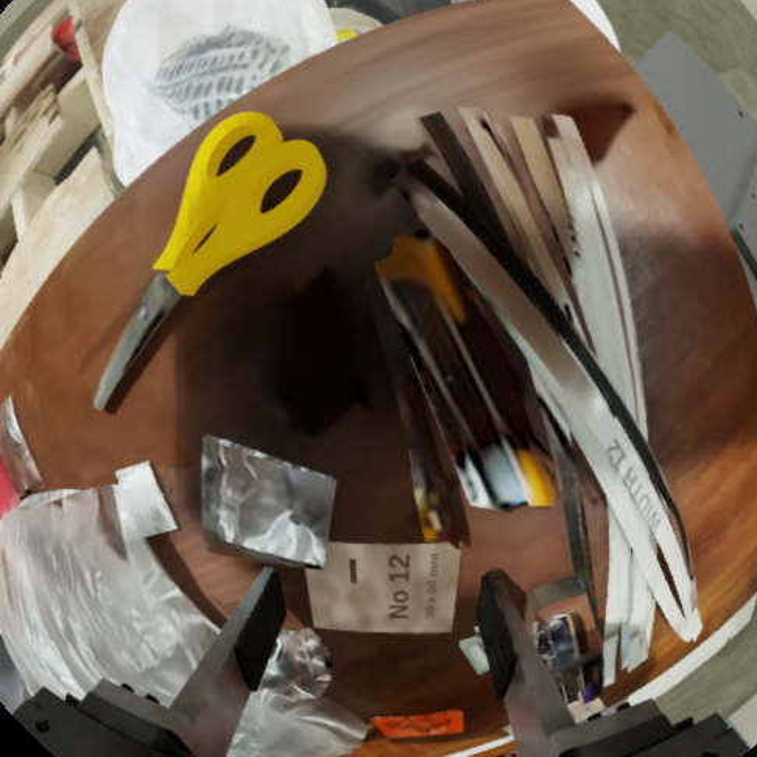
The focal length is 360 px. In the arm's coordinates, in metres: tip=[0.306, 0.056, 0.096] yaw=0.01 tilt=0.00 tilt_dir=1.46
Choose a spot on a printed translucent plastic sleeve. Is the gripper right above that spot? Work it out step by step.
Printed translucent plastic sleeve: at (391, 603)
Spot straight below the gripper: (380, 591)
Error right in the image ≈ 0.005 m
Error up in the image ≈ -0.008 m
Image right, in the arm's axes = (cos(yaw), sin(yaw)) = (cos(0.01), sin(0.01)) = (1.000, 0.010)
Image up, in the arm's axes = (-sin(yaw), cos(yaw)) = (-0.010, 1.000)
Move = error right * image right + error up * image up = 0.005 * (1.000, 0.010) + (-0.008) * (-0.010, 1.000) = (0.005, -0.008) m
Goal = tip + move = (0.306, 0.056) + (0.005, -0.008) = (0.311, 0.048) m
Length of the move = sqrt(0.005^2 + (-0.008)^2) = 0.009 m
Lined up (within 0.02 m)? 0.009 < 0.02, so yes
